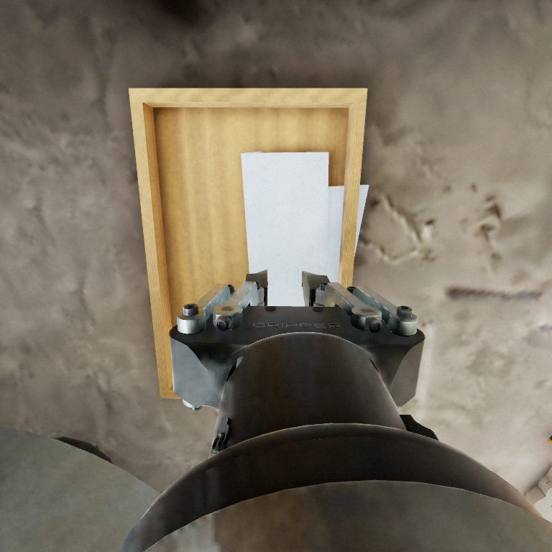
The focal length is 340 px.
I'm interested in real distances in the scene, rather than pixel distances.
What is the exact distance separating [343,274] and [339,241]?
0.027 meters

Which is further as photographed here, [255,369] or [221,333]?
[221,333]

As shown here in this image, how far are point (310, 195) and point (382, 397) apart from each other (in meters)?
0.185

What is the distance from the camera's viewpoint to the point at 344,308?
0.462ft

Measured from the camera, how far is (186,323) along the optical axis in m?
0.117

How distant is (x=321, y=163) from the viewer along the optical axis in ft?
0.768

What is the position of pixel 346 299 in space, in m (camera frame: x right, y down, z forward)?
(0.029, 0.010, 0.139)

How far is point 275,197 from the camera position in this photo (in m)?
0.241

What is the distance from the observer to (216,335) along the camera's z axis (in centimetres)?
12.0

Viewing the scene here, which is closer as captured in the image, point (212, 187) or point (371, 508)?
point (371, 508)

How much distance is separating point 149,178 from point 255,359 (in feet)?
0.609

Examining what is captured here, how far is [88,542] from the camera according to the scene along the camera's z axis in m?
0.199

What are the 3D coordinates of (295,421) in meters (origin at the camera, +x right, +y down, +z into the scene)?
(0.003, 0.027, 0.062)

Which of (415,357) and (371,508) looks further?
(415,357)

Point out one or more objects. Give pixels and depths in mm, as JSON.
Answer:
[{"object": "wooden tray", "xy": [353, 118], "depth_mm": 214}]

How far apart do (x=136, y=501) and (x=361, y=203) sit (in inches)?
10.36

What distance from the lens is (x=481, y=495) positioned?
0.115 feet

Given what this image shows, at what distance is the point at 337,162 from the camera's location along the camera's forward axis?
238 mm
